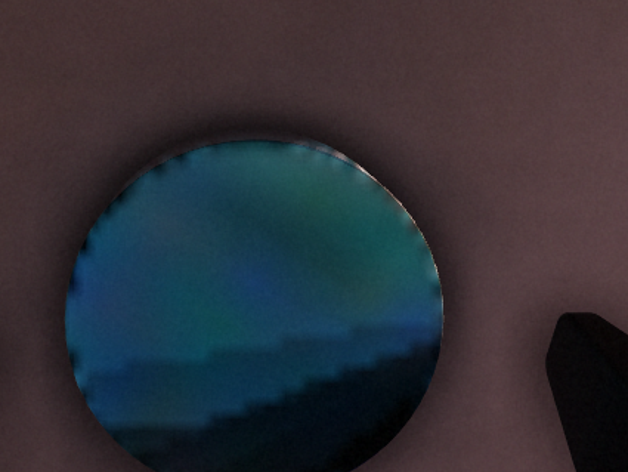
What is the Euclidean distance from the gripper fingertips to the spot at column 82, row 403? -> 3.5 centimeters away.
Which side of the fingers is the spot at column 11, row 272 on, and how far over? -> I'd say 3.8 centimeters left.
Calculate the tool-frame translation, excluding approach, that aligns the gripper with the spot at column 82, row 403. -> Shift 2.8 centimeters left and 2.0 centimeters down.
